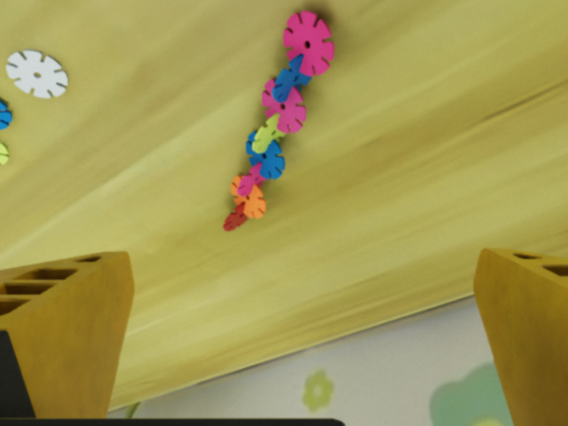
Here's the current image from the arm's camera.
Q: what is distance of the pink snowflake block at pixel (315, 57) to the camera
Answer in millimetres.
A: Roughly 283 mm.
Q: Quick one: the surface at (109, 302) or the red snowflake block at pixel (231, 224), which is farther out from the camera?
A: The red snowflake block at pixel (231, 224).
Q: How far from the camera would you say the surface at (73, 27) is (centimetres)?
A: Roughly 28.8 cm.
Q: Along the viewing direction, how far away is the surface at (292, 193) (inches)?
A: Roughly 15.7 in.
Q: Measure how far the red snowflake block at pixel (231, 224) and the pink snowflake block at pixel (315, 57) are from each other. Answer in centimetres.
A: Roughly 15.3 cm.
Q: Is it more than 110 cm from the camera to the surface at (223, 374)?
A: Nope.
